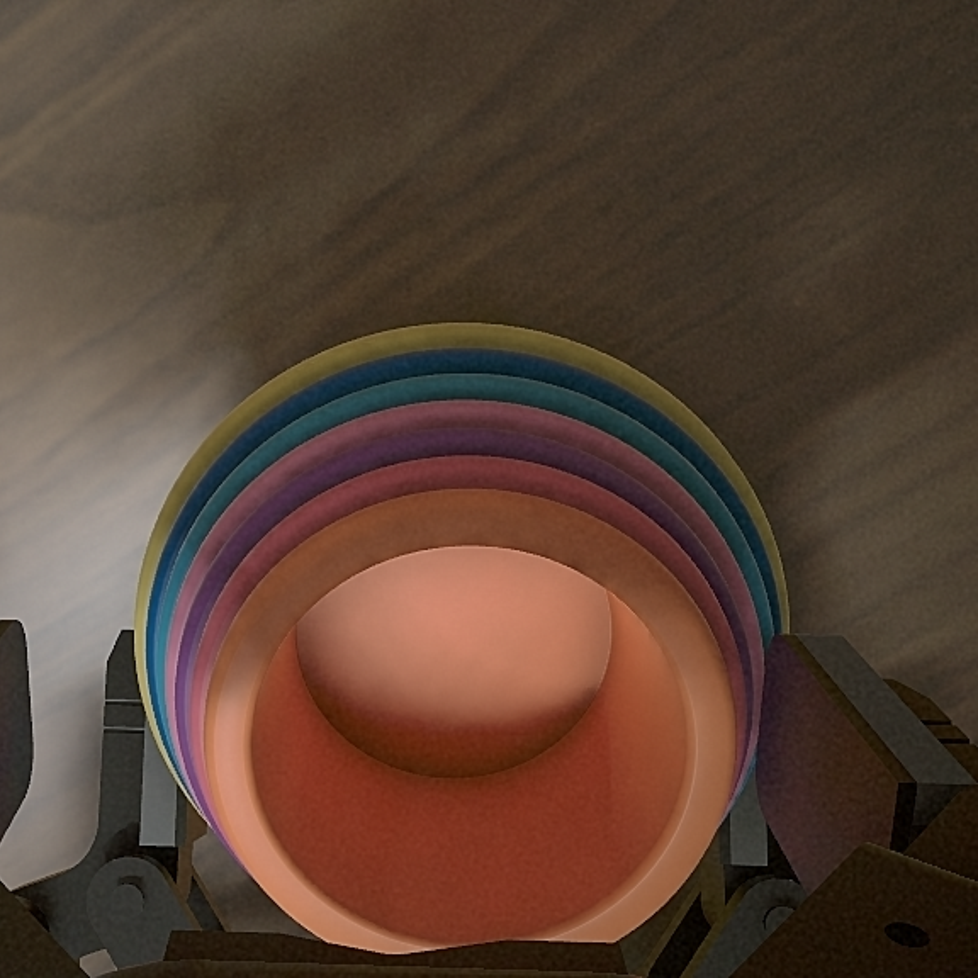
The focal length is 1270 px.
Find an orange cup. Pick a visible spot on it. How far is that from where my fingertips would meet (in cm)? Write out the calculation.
Where the fingertips would meet: pixel (390, 682), depth ~ 15.3 cm
Orange cup: pixel (347, 700), depth ~ 17.8 cm
Forward = object depth - fingertip depth = 17.8 - 15.3 = 2.5 cm
Right of the fingertips ~ -0.5 cm
Down from the fingertips ~ 0.6 cm
Straight-line distance = sqrt(forward**2 + right**2 + down**2) = sqrt(2.5**2 + (-0.5)**2 + 0.6**2) = 2.6 cm
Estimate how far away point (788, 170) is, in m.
0.193
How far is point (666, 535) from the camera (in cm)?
13.9
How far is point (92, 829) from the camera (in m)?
0.230
